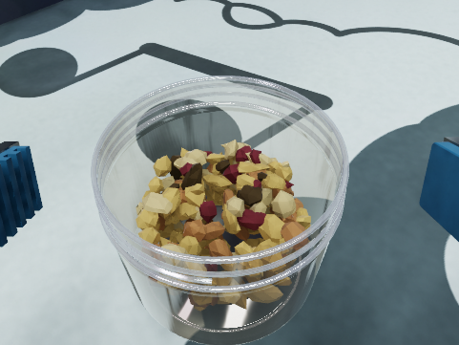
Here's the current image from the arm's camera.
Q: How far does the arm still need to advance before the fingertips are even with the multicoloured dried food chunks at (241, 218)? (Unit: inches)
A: 1.4 in
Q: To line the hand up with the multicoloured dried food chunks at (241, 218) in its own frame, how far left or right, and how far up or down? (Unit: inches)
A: right by 0.3 in; down by 1.2 in
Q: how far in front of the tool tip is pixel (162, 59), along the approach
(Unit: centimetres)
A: 20.0 cm
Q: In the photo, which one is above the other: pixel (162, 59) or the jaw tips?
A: pixel (162, 59)
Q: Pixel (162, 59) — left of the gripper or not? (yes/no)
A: yes
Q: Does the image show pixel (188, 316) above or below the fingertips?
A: below
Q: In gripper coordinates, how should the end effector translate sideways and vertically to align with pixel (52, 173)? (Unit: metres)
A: left by 0.093 m; down by 0.042 m
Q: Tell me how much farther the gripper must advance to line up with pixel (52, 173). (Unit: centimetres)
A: 10.1 cm
